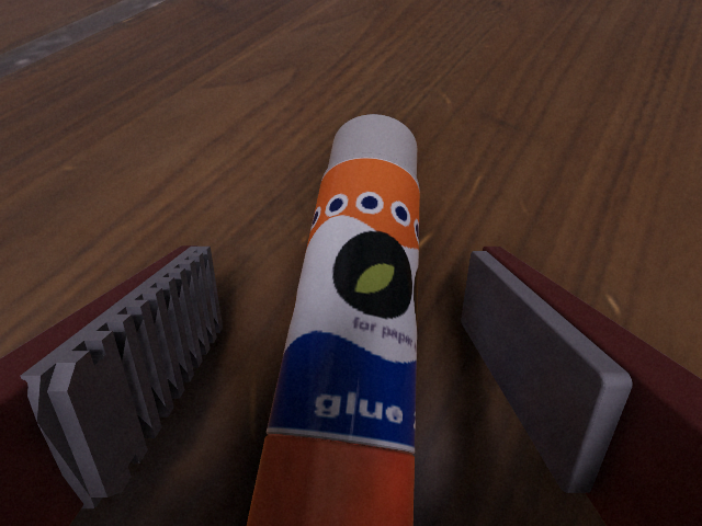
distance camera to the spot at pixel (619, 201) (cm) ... 11.1
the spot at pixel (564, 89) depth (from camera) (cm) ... 14.1
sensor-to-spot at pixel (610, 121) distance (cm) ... 13.1
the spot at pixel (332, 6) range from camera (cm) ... 17.6
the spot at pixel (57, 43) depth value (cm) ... 15.4
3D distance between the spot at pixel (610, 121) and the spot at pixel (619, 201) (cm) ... 4.3
